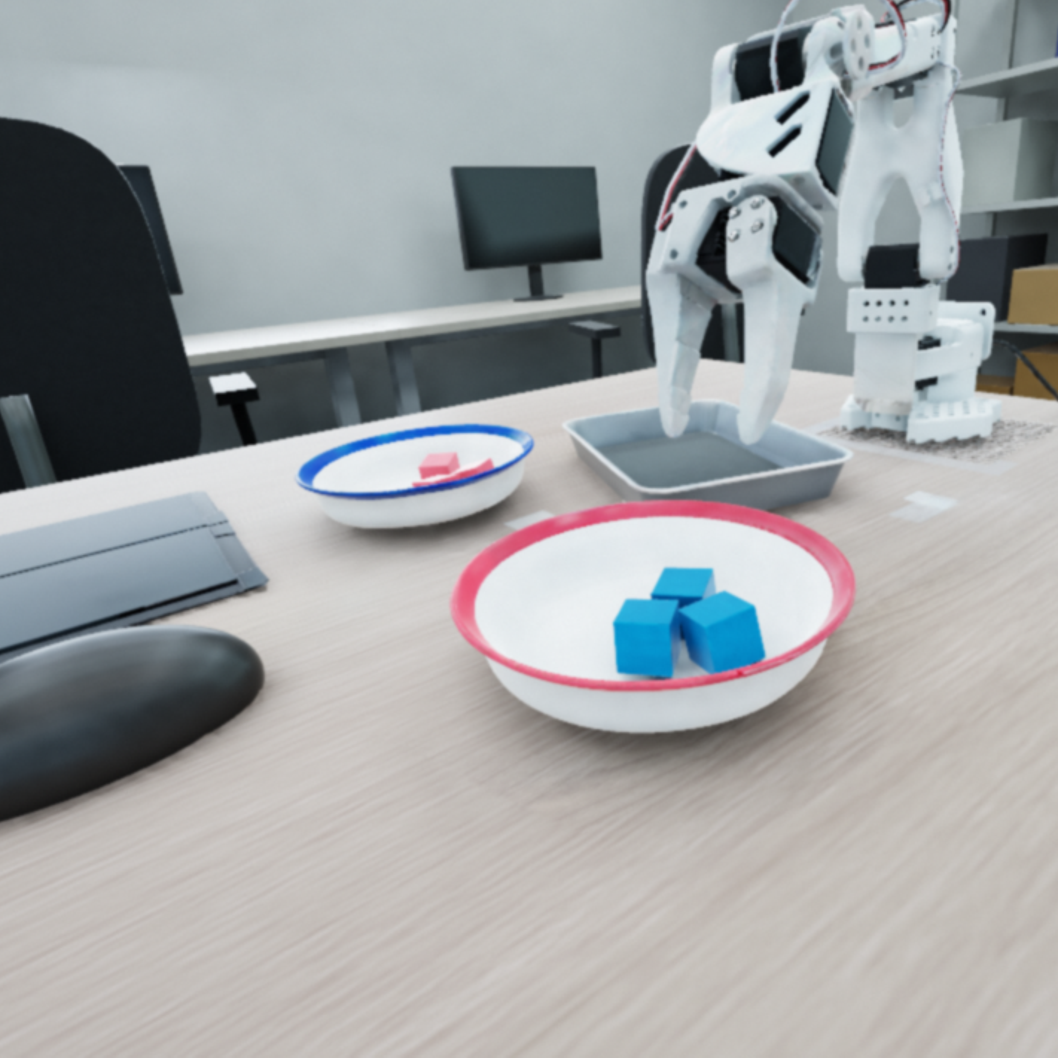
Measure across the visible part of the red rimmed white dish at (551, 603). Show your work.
Actual span: about 12.8 cm
Opposite edges: (451, 616), (847, 616)
Apparent span = 847 - 451 = 396 px
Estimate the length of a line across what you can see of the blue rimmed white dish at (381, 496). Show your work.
Actual span: about 11.5 cm
Opposite edges: (312, 492), (523, 461)
Apparent span = sqrt((523 - 312)^2 + (492 - 461)^2) = 213 px
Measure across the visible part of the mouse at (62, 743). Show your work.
Actual span: about 5.0 cm
Opposite edges: (29, 653), (82, 794)
Apparent span = sqrt((82 - 29)^2 + (794 - 653)^2) = 151 px
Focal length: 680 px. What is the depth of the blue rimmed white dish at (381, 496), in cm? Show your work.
Depth = focal length * actual span / apparent span = 680 * 11.5 / 213 = 36.7 cm
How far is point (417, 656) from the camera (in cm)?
26.9
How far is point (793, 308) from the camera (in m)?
0.264
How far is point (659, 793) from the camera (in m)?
0.193
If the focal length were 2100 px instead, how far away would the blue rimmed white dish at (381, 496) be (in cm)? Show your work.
Depth = focal length * actual span / apparent span = 2100 * 11.5 / 213 = 113.4 cm
